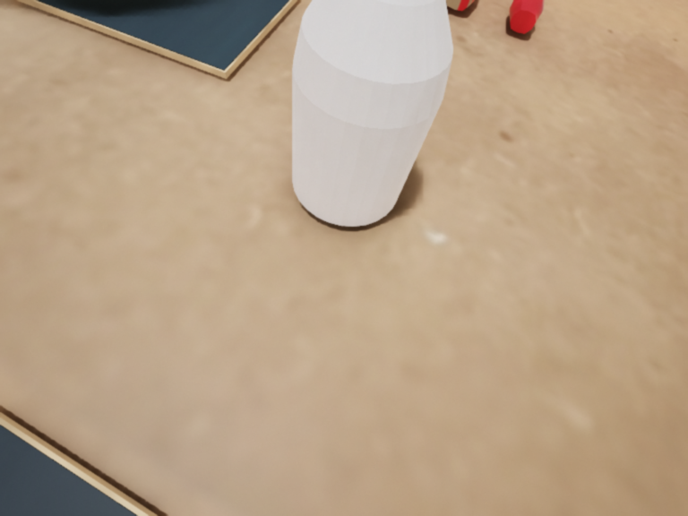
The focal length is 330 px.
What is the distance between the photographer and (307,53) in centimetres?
7.3

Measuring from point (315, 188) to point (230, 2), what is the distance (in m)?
0.129

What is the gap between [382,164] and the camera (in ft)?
0.291

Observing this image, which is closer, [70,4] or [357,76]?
[357,76]

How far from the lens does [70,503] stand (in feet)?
0.235

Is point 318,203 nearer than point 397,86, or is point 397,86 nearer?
point 397,86

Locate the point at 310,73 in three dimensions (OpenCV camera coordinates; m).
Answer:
(-0.008, -0.041, 0.075)

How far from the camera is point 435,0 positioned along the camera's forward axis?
0.215ft

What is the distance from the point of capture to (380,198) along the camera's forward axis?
0.341 ft

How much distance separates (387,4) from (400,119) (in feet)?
0.071

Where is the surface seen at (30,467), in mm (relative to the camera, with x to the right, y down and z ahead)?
(-69, 46, 73)

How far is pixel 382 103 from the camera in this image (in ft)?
0.239

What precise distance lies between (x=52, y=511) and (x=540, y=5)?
28.3 centimetres

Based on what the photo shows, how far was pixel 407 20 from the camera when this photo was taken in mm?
64

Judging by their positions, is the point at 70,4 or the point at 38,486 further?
the point at 70,4

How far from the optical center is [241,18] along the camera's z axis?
15.9cm

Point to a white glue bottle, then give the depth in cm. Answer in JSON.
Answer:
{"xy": [380, 129], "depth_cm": 7.8}

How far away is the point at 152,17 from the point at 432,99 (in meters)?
0.147
